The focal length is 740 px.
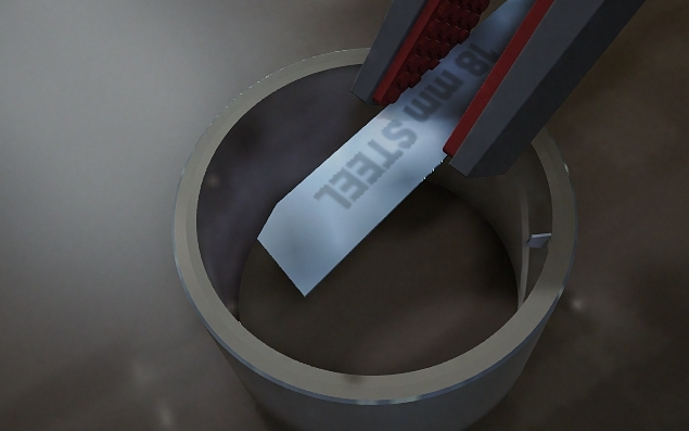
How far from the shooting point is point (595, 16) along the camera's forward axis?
0.12 metres

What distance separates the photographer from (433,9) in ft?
0.46

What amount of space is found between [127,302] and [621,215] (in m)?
0.14

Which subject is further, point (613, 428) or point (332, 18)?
point (332, 18)

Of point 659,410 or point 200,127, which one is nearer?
point 659,410

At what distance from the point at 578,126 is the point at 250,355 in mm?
132

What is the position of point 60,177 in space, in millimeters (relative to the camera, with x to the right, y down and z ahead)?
(-85, -11, 226)

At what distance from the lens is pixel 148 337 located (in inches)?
7.88

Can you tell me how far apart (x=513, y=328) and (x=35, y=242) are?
0.14 m

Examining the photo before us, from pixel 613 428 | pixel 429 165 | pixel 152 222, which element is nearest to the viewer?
pixel 429 165

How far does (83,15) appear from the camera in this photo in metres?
0.26

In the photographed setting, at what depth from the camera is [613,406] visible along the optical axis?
184 mm

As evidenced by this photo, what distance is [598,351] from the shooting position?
19.1 cm

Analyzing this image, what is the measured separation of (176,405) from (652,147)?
154 millimetres

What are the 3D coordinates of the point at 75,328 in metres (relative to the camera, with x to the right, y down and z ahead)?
(-0.072, 0.030, 0.203)

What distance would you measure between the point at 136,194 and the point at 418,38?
11.3cm

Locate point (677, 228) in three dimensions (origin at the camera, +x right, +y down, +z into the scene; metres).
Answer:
(0.094, 0.004, 0.206)

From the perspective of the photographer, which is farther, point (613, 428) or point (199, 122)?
point (199, 122)

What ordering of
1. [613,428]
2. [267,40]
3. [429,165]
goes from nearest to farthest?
1. [429,165]
2. [613,428]
3. [267,40]

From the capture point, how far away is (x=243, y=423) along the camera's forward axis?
0.19 meters

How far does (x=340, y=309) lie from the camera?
7.89 inches

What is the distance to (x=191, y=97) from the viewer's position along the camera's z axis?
0.781 ft

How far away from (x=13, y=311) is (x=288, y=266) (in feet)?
0.35
